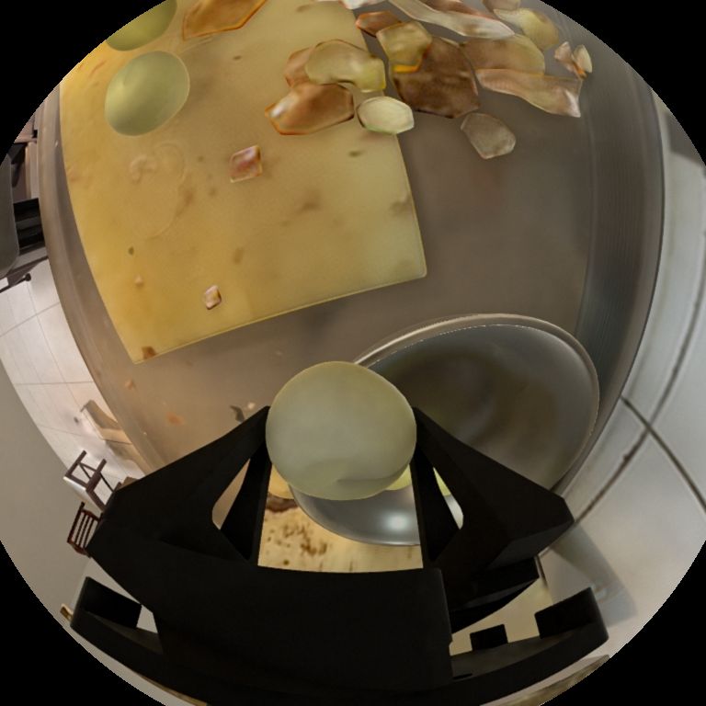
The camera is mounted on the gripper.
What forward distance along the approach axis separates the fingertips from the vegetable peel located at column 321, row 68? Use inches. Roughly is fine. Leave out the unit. 3
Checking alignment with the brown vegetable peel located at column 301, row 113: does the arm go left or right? left
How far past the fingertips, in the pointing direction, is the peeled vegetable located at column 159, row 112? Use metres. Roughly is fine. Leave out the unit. 0.07
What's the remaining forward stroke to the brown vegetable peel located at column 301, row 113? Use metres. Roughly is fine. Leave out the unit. 0.09
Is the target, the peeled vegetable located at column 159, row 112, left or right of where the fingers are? left
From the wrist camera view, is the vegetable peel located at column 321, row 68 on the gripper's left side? Yep.
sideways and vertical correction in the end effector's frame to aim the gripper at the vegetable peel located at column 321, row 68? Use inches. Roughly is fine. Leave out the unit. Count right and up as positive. (-1, 7)
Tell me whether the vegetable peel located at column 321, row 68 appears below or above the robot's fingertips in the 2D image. Above.
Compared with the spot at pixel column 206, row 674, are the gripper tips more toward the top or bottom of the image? Top.
